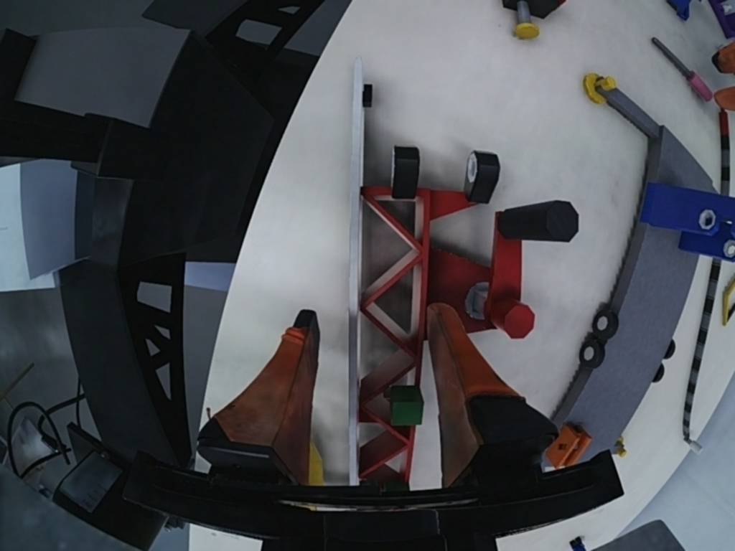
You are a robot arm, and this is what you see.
> When you look at this photo, can you tell me which of the two, the large grey platform at (672, 252) or the black handle at (530, 224), is positioned farther away from the camera that took it?
A) the black handle
B) the large grey platform
B) the large grey platform
> Does the camera see the chain at (691, 380) at a greater distance than the spot at pixel (603, 125)?
A) Yes
B) No
A) Yes
> the camera and the spot at pixel (413, 435) more than 400 mm apart?
A) Yes
B) No
B) No
